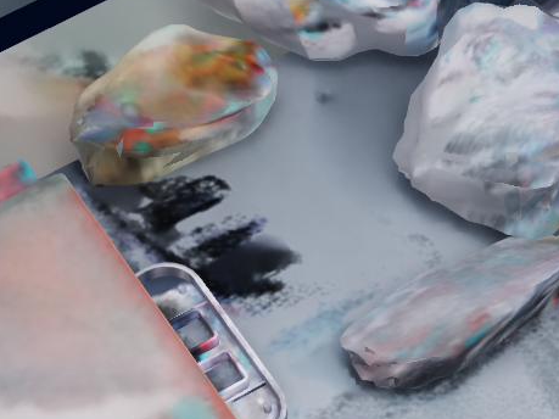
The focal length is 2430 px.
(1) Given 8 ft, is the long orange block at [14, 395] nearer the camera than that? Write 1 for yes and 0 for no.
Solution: 1
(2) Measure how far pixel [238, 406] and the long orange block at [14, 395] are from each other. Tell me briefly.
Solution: Around 0.6 ft, point to point.
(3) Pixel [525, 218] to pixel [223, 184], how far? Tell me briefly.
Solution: Roughly 0.6 ft.
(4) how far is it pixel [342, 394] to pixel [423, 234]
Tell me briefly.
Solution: 0.4 ft
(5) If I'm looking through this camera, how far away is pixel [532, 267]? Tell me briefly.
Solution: About 4.4 ft.
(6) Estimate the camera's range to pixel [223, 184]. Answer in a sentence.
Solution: It's 4.8 ft away.
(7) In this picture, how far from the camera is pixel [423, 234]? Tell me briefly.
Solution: 4.6 ft, roughly.
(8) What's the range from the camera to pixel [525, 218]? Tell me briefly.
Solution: Depth: 4.5 ft.
